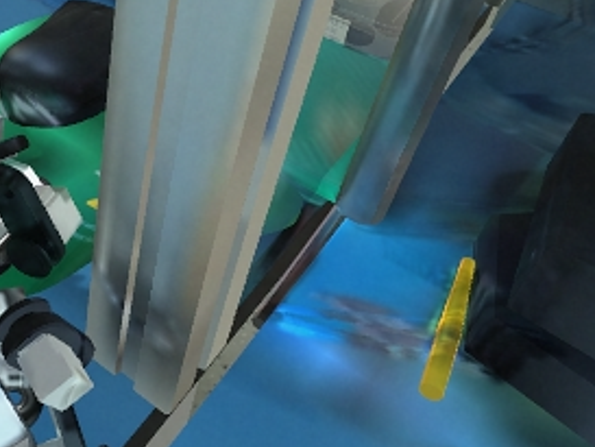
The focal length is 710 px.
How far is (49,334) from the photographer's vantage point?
0.23m

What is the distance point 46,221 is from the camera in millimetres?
277

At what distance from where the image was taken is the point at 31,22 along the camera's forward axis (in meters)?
0.43

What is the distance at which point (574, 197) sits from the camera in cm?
31.3

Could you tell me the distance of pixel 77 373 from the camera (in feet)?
0.77

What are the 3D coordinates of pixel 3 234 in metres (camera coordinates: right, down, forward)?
(-0.130, 0.006, 0.294)

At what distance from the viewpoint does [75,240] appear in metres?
0.31

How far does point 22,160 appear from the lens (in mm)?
346

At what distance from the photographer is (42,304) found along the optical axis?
9.52 inches

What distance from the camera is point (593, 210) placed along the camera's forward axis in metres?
0.31
